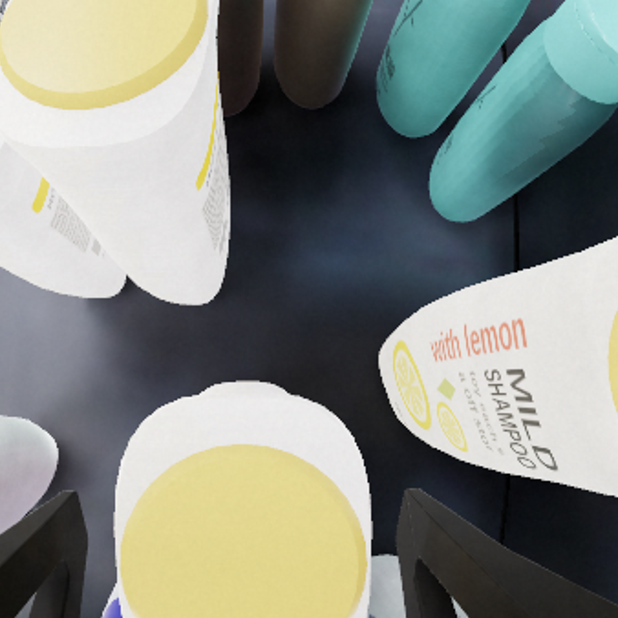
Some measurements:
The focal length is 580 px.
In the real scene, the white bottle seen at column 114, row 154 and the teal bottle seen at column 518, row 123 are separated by 166 mm, point to point.
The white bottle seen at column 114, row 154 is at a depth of 101 mm.
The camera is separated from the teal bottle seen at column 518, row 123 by 212 mm.
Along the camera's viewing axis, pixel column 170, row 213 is 140 mm out.
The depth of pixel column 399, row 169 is 334 mm.
